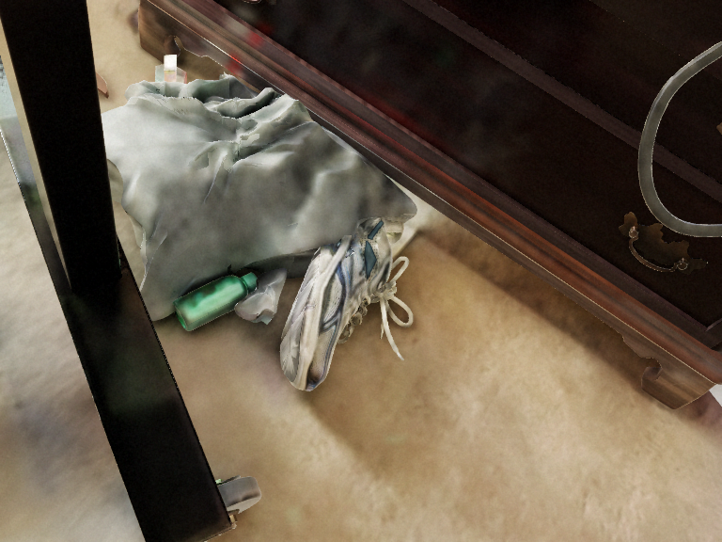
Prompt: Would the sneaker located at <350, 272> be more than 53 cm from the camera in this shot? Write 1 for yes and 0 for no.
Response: 1

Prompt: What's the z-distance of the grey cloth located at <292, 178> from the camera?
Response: 81.2 cm

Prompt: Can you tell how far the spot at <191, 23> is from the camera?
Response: 93.0 cm

